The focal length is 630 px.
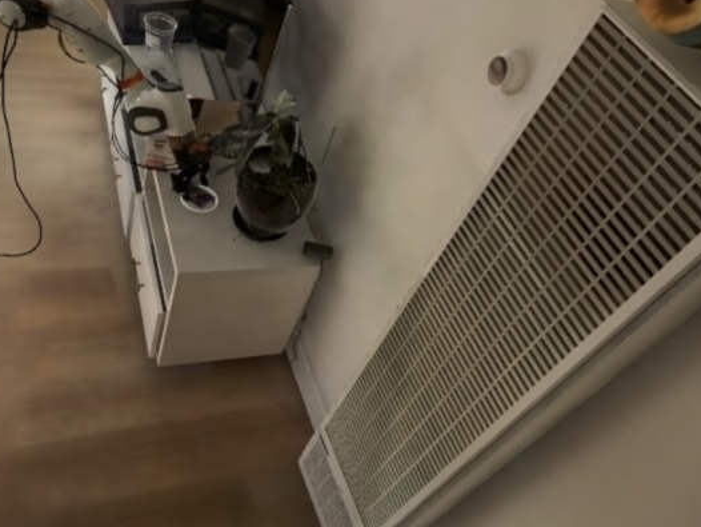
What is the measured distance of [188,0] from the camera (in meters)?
2.395

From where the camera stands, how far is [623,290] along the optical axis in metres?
0.959

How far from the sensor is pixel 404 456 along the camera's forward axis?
1.516m

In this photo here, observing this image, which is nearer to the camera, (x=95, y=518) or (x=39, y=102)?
(x=95, y=518)

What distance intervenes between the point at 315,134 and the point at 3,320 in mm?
1239

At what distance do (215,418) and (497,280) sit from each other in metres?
1.320

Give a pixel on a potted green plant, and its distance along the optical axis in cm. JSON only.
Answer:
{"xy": [273, 179], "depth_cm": 183.6}

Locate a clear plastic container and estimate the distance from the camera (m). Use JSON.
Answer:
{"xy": [153, 40], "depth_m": 2.290}

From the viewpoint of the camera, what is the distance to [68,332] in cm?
217.3

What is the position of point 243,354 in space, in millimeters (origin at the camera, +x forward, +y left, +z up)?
(2238, 383, -323)

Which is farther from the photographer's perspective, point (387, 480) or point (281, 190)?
point (281, 190)

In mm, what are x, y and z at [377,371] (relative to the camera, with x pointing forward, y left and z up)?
(1586, -68, -270)

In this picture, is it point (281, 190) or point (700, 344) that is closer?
point (700, 344)

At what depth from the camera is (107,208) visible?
8.502ft

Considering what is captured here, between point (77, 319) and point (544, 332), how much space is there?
172.3cm

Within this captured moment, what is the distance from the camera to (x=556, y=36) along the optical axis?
1.199 m

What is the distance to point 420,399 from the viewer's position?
143.7 centimetres

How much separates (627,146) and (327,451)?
128.5cm

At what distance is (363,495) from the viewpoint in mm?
1710
